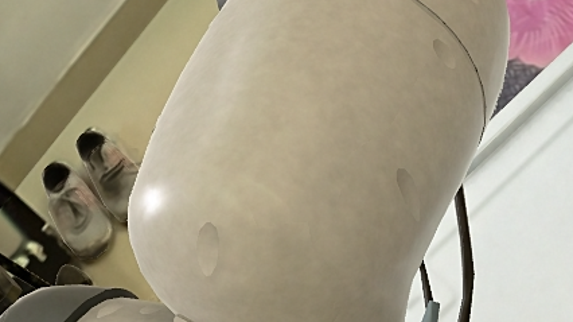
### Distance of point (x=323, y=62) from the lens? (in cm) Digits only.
30.7

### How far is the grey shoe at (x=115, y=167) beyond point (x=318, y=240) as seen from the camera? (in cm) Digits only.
191.8

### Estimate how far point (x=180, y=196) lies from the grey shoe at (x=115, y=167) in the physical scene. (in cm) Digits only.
194.5

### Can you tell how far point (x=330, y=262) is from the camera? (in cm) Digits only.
28.8

